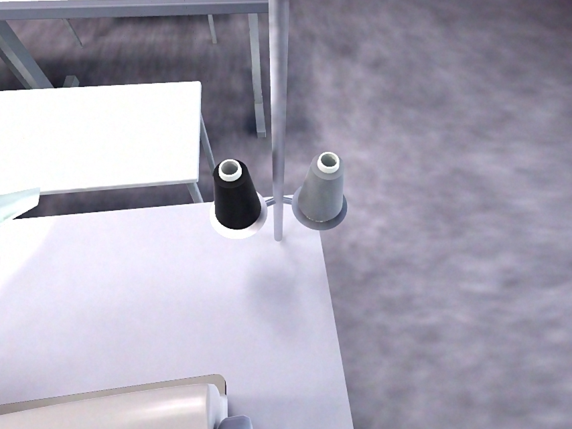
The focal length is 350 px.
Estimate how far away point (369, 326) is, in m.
1.281
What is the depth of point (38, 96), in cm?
110.9
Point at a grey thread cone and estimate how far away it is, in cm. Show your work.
Position in the image: (317, 195)
Endpoints: (302, 185), (343, 187)
Apparent size = sqrt((343 - 302)**2 + (187 - 185)**2) = 41 px
Real size ~ 5.7 cm
Depth = focal length * real size / apparent size = 350 * 5.7 / 41 = 48.7 cm
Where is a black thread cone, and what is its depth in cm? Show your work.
Position in the image: (236, 207)
Endpoints: (214, 195), (257, 193)
Apparent size = sqrt((257 - 214)**2 + (195 - 193)**2) = 43 px
Real size ~ 5.7 cm
Depth = focal length * real size / apparent size = 350 * 5.7 / 43 = 46.4 cm
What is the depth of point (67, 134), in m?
1.033
